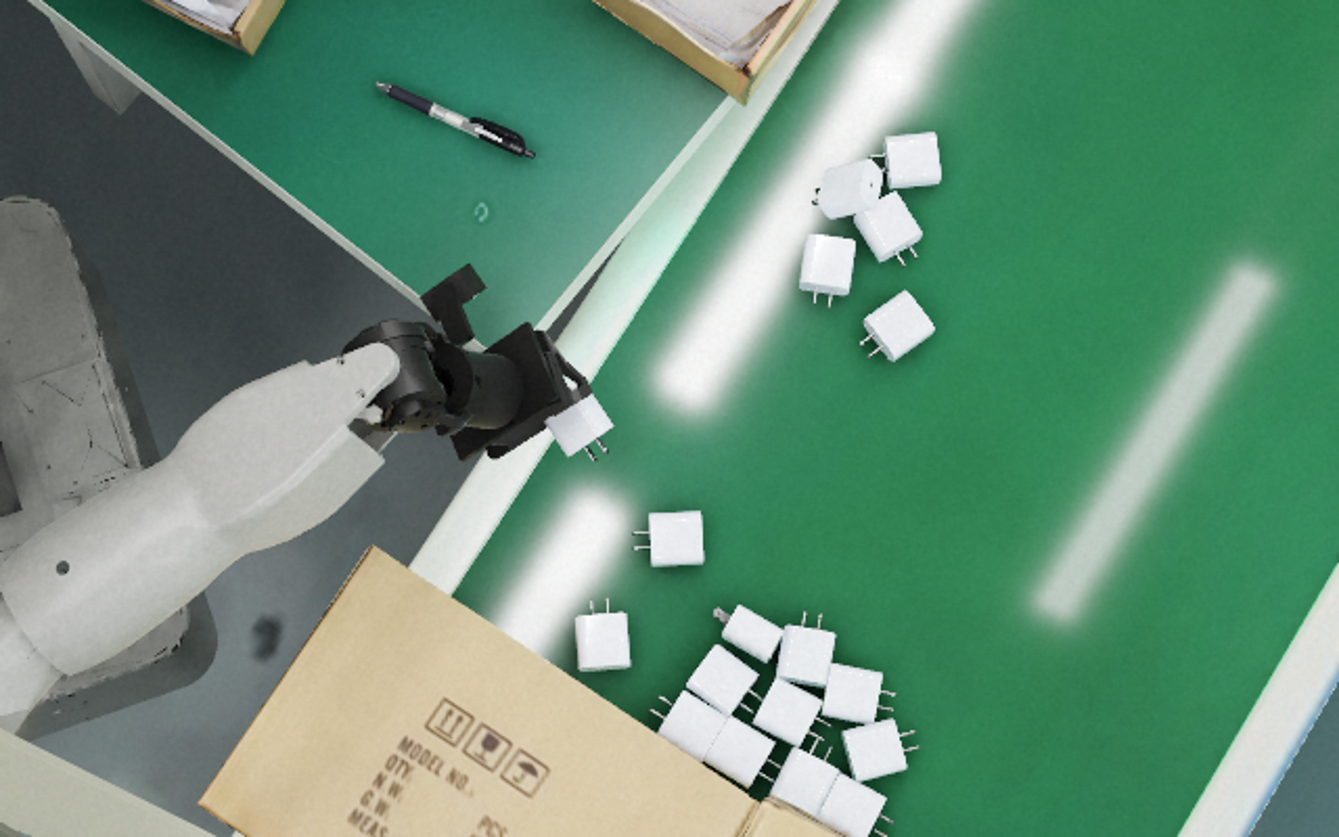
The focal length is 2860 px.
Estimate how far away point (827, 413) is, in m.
2.381
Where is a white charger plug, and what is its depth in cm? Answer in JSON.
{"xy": [593, 419], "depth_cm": 224.4}
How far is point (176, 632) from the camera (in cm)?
278.1
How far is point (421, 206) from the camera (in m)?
2.345
